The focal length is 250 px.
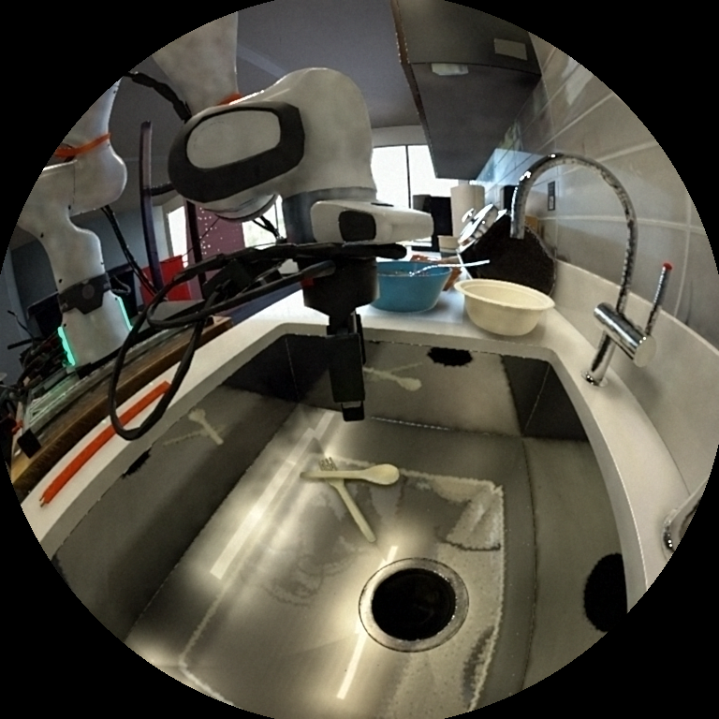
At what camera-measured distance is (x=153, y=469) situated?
18.6 cm

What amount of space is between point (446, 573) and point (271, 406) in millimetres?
348

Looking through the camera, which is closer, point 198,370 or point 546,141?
point 198,370

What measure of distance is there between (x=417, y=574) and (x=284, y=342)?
39.1 centimetres

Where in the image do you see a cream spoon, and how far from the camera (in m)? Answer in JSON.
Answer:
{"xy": [383, 477], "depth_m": 0.329}

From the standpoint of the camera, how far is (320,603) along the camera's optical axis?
0.589 ft

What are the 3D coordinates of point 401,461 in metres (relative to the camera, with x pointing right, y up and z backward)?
(0.062, -0.151, -0.354)

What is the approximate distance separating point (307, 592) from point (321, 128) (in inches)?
16.92

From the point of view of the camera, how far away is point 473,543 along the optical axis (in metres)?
0.228

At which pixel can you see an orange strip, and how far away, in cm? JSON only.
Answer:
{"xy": [98, 442], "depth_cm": 15.0}

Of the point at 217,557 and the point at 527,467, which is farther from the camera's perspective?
the point at 527,467

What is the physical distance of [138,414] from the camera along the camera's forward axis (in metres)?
0.198

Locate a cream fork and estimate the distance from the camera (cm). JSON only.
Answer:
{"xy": [365, 529], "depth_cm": 25.8}

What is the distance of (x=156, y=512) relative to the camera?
0.591ft

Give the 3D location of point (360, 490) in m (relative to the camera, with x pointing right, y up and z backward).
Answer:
(0.002, -0.178, -0.316)

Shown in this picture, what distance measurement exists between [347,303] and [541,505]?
330mm

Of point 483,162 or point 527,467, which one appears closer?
point 527,467

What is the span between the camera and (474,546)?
8.83 inches

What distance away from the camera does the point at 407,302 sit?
0.381 meters

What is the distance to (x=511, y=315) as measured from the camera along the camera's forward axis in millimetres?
280

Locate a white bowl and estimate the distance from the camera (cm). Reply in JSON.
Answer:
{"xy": [500, 304], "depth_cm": 26.7}
